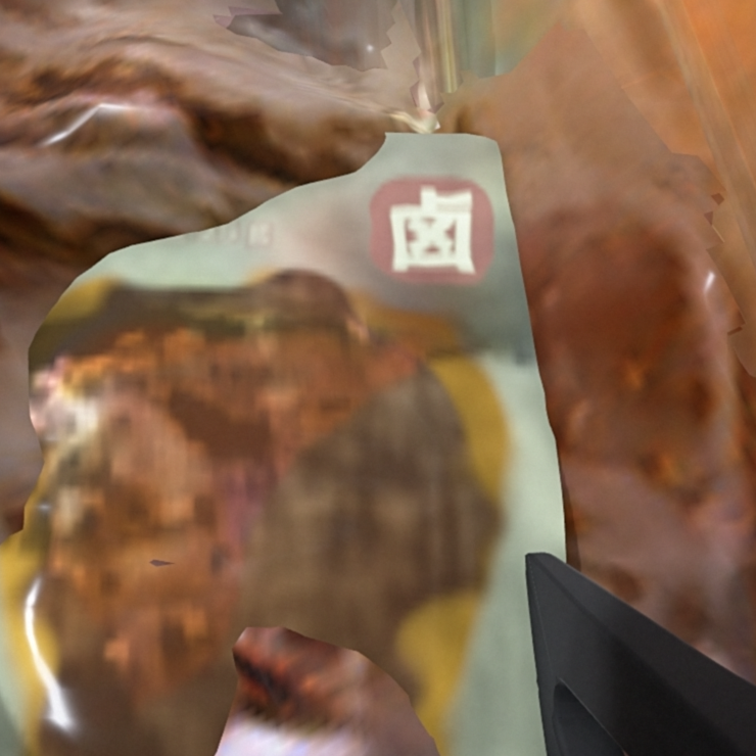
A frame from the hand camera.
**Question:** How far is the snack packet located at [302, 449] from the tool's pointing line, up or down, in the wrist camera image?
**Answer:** Up 0.7 in

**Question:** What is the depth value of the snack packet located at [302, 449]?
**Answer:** 4.5 in

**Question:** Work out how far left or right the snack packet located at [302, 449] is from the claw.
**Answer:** Right 0.4 in

